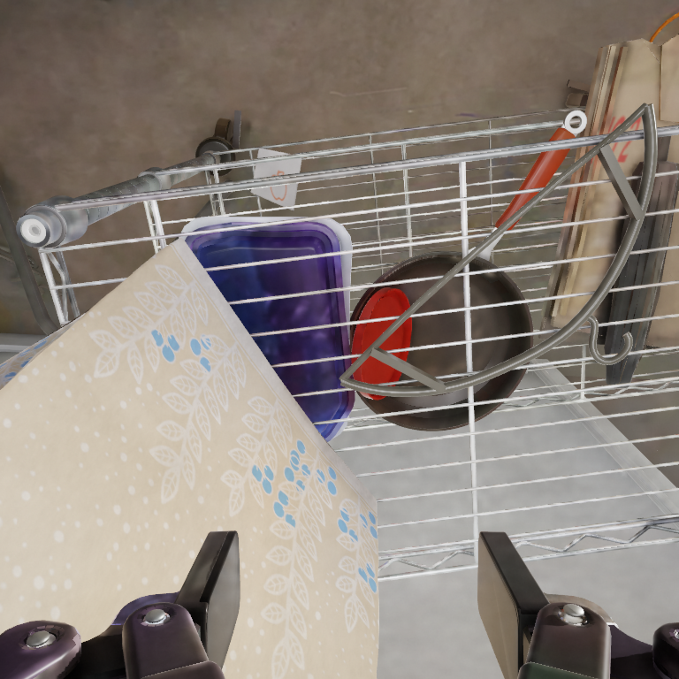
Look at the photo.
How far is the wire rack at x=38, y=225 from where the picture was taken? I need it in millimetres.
About 422 mm
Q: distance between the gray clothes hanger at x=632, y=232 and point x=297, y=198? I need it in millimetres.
About 1049 mm
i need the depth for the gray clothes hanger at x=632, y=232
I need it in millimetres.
About 451 mm
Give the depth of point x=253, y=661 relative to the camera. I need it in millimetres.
About 322 mm
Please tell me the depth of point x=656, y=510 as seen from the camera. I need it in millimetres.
About 1000 mm
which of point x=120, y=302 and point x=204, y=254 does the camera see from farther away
Point x=204, y=254
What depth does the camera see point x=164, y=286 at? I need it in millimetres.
About 396 mm
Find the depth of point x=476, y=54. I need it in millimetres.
About 1322 mm
